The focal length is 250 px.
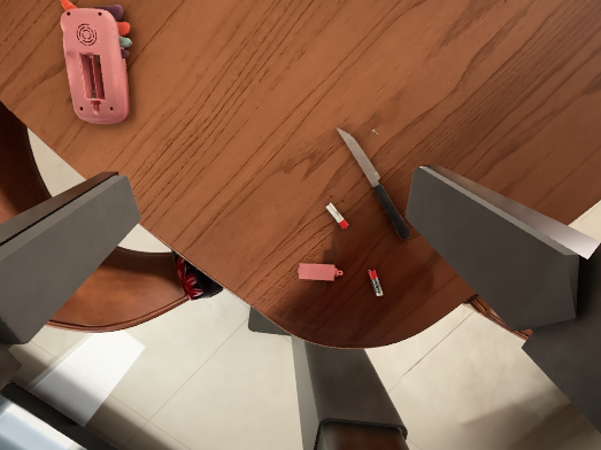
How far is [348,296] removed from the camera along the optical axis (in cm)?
41.0

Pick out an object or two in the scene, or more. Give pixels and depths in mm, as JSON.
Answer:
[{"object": "black handled knife", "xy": [367, 168], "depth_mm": 371}, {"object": "pink toy phone", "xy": [91, 69], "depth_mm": 301}, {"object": "pink battery cover", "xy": [303, 269], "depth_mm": 390}]

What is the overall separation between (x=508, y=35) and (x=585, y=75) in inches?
5.00

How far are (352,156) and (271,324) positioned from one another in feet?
3.26

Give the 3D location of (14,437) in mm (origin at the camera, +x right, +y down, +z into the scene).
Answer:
(-1311, 975, 1046)

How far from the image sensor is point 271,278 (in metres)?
0.39

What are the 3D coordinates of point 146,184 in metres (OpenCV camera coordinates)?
(-0.222, -0.058, 0.344)

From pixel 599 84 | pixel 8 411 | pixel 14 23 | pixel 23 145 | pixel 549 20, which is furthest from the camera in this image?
pixel 8 411

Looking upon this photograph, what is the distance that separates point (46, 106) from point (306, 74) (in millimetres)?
352

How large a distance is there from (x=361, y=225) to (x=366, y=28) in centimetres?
26.5

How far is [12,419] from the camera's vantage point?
102.9 centimetres

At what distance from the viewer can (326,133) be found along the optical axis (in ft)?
1.18

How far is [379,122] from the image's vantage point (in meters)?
0.36

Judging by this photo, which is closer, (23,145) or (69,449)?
(23,145)

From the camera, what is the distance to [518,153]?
39.6cm

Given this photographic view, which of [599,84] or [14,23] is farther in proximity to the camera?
[599,84]

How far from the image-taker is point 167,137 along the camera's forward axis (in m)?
0.34

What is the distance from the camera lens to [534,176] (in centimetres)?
40.5
